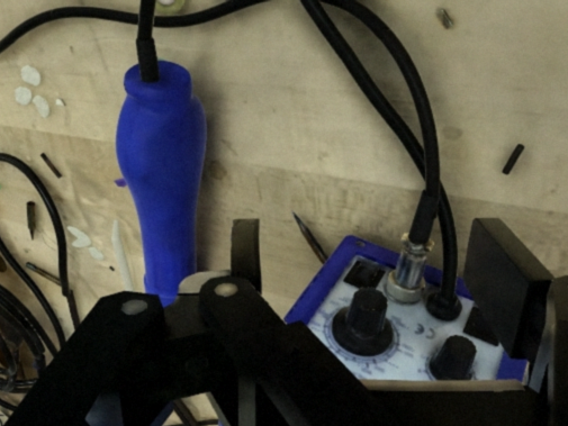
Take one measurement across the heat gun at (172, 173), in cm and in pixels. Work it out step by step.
Physical span ≈ 4.5 cm
Edges: (120, 170), (201, 175)
Apparent span = √((201 - 120)² + (175 - 170)²) = 81 px
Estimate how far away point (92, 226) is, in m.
0.433
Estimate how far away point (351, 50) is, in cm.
24.3
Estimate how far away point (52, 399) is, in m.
0.089
